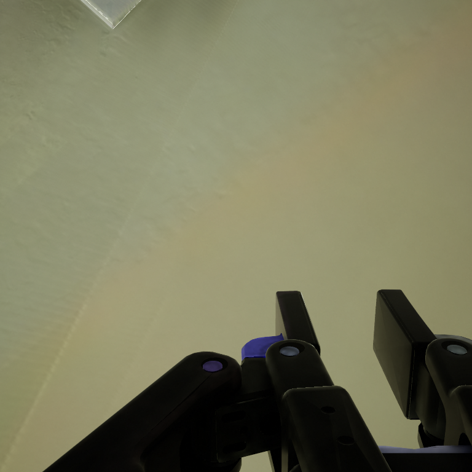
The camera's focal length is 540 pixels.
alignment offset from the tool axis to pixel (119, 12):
Left by 12.8 cm; up by 12.6 cm
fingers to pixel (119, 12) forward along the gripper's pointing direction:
32.0 cm
